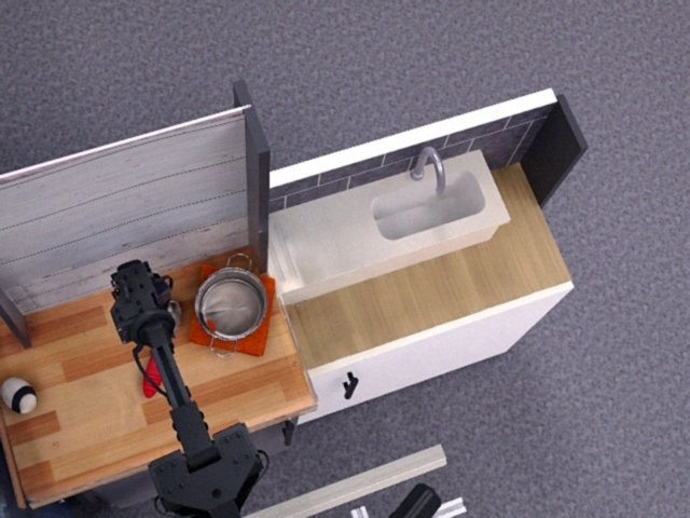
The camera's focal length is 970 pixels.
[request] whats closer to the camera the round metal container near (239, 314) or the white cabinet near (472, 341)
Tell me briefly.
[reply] the round metal container
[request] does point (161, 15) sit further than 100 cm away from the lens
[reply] Yes
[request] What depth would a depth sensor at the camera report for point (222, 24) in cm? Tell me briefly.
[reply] Close to 219 cm.
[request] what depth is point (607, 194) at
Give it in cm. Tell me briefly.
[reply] Maybe 214 cm.
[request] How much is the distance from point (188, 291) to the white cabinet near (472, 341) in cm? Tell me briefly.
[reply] The distance is about 56 cm.
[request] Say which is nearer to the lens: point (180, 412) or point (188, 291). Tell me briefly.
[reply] The nearer one is point (180, 412).
